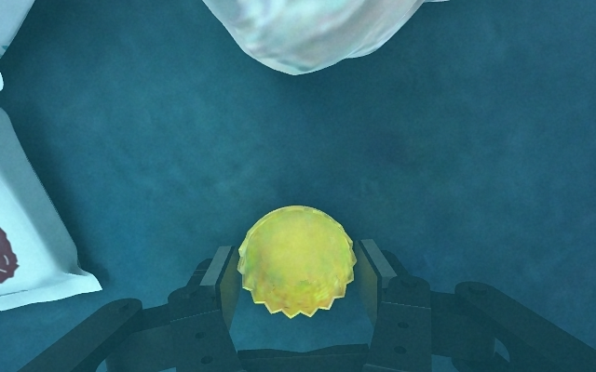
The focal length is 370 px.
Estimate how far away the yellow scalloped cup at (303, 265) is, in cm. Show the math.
Physical span ≈ 4.7 cm
Edge pixels: (246, 234), (345, 289)
Apparent span = √((345 − 246)² + (289 − 234)²) = 113 px
Depth = focal length × physical span / apparent span = 370 × 4.7 / 113 = 15.4 cm
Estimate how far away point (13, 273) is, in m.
0.146
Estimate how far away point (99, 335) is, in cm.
9.3
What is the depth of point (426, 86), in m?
0.157
